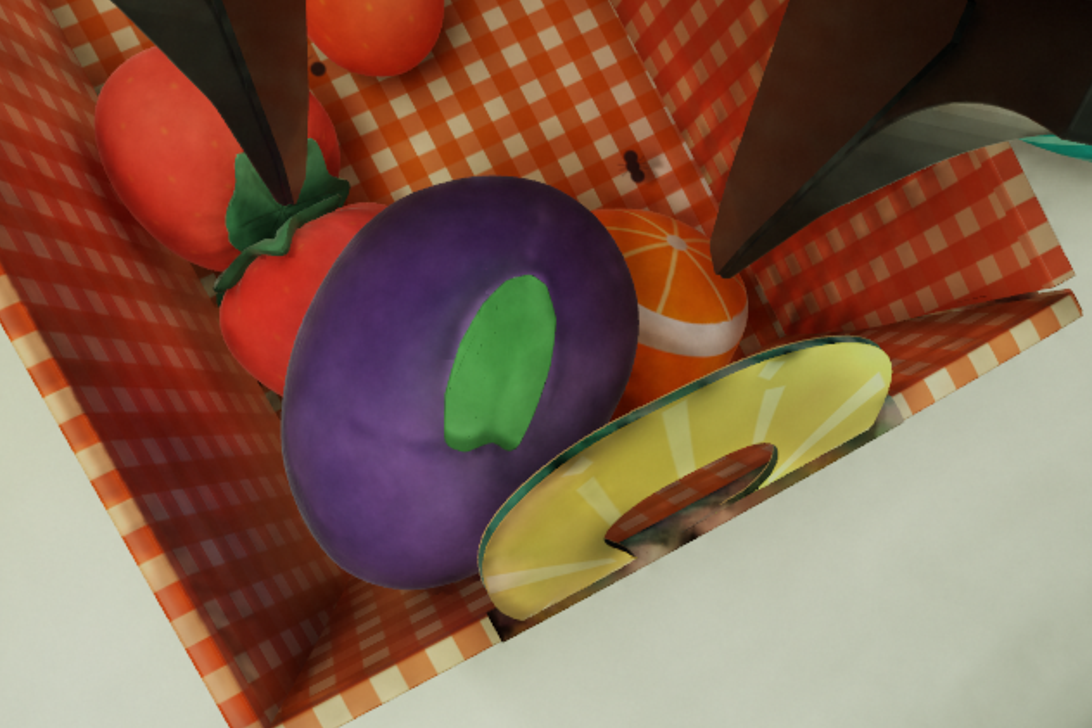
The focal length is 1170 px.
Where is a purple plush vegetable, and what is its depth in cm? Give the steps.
Position in the image: (403, 346)
Edges: (307, 527), (587, 207)
Span in the image = sqrt((587 - 307)^2 + (527 - 207)^2) = 425 px
Real span ≈ 7.8 cm
Distance from the camera = focal length * real span / span in the image = 1170 * 7.8 / 425 = 21.5 cm
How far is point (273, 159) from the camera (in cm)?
17.4
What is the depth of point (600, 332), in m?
0.206
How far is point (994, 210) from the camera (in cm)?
23.3
